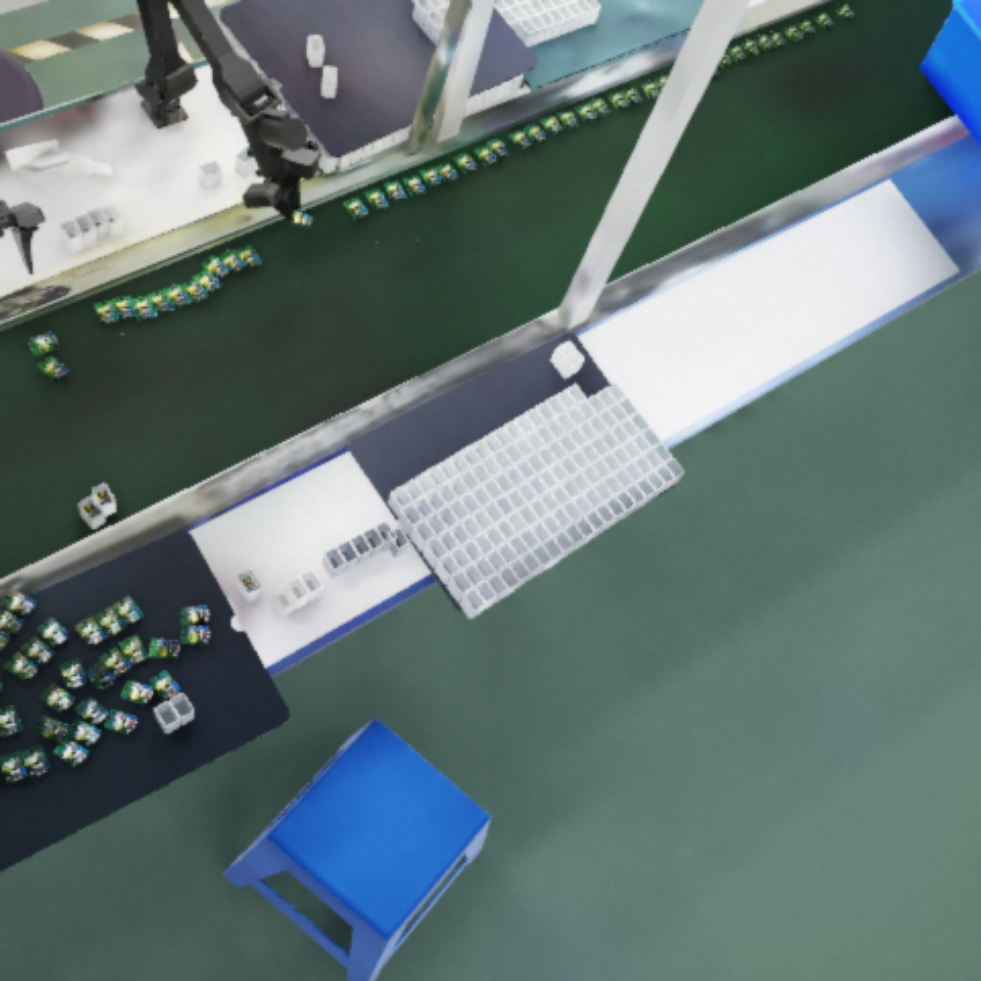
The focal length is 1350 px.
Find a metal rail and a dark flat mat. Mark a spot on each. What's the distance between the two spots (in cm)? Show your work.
Metal rail: at (7, 309), depth ≈ 231.8 cm
Dark flat mat: at (92, 793), depth ≈ 206.8 cm
Difference in the image plane ≈ 81.9 cm
Depth difference = 231.8 − 206.8 = 25.0 cm
Distance = √(difference in the image plane² + depth difference²) = √(81.9² + 25.0²) = 85.6 cm
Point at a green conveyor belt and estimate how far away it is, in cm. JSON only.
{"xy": [252, 383], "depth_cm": 242.9}
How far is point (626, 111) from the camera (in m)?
2.946
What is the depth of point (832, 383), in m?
3.757
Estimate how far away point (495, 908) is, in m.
2.926
